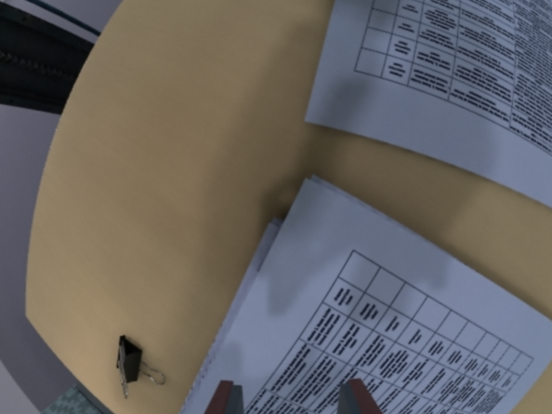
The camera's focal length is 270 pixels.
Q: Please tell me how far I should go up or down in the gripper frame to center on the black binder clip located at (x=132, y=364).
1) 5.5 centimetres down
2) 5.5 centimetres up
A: 1
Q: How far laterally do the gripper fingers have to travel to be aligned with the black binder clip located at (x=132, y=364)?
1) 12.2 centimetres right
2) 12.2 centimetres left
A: 2
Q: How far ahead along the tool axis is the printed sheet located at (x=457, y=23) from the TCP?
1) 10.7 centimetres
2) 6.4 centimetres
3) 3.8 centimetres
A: 3
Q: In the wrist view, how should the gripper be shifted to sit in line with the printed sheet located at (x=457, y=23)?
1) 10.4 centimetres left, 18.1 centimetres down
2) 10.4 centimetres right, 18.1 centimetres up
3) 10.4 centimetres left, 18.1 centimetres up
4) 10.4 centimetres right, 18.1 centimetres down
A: 2
